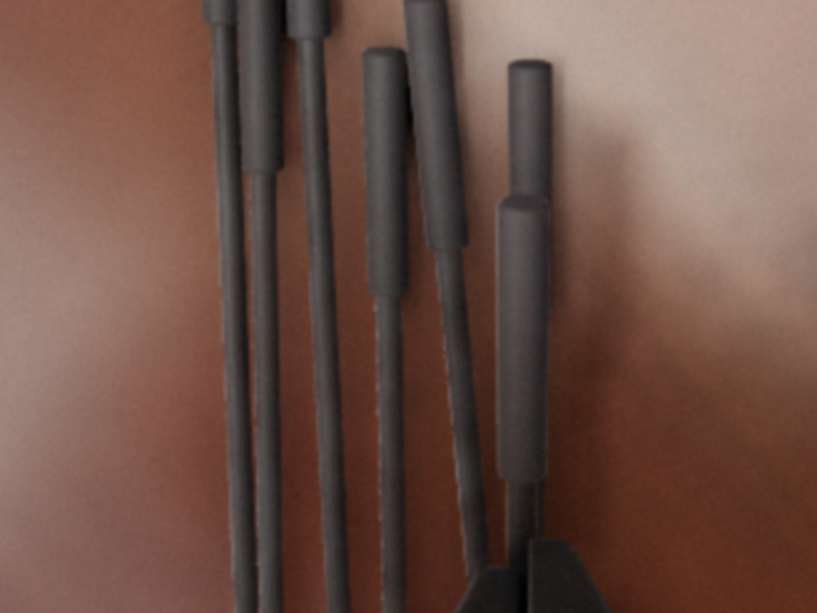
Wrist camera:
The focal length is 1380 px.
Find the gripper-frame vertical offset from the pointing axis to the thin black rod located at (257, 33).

up by 3.8 cm

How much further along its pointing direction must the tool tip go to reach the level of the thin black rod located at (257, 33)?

3.0 cm

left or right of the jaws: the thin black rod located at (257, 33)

left

